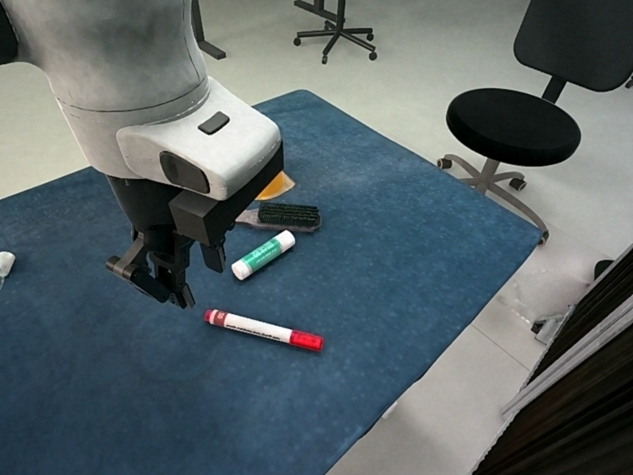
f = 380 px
Prompt: Let me know how far beyond the point at <120, 387> the point at <11, 248> sits along the viewing direction.
1) 12.1 cm 2) 17.4 cm
Response: 1) 12.1 cm

Prompt: Let me know how far beyond the point at <282, 149> the chair at <494, 133> sits along the viewing direction.
1) 53.1 cm 2) 202.0 cm 3) 394.2 cm 4) 103.6 cm
Response: 4) 103.6 cm

Prompt: Let me know how far beyond the point at <212, 169> the point at <302, 383> sits along the viewing direction.
1) 38.7 cm 2) 11.4 cm 3) 71.5 cm 4) 21.0 cm
Response: 4) 21.0 cm

Prompt: How far is the point at <427, 302> from me, looking through this camera?
1) 75.7 cm 2) 49.8 cm
Response: 2) 49.8 cm

Prompt: the depth at the point at <316, 352>?
1) 44.4 cm 2) 79.3 cm
Response: 1) 44.4 cm

Prompt: Judging from the image, how far is the point at <11, 248> from the point at <427, 302>?
1) 57.0 cm 2) 237.5 cm 3) 147.6 cm 4) 91.7 cm
Response: 1) 57.0 cm

